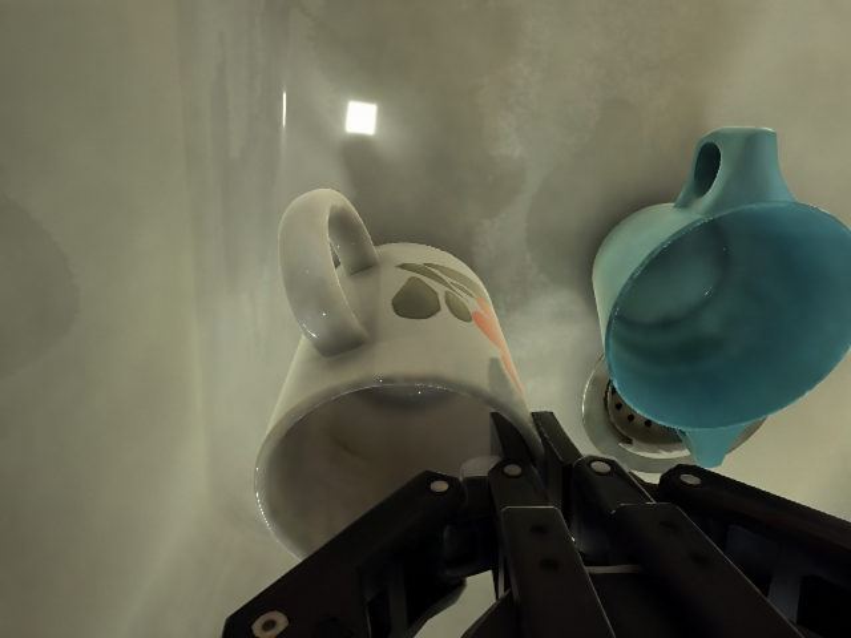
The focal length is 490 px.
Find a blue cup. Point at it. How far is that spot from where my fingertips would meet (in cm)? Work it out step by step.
Where the fingertips would meet: pixel (518, 441), depth ≈ 16.5 cm
Blue cup: pixel (716, 318), depth ≈ 24.2 cm
Ahead = object depth - fingertip depth = 24.2 - 16.5 = 7.7 cm
Right of the fingertips ≈ 11.2 cm
Down from the fingertips ≈ -4.1 cm
Distance = √(ahead² + right² + down²) = √(7.7² + 11.2² + (-4.1)²) = 14.2 cm
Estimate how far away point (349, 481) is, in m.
0.185
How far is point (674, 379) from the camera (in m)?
0.228
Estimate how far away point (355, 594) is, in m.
0.080
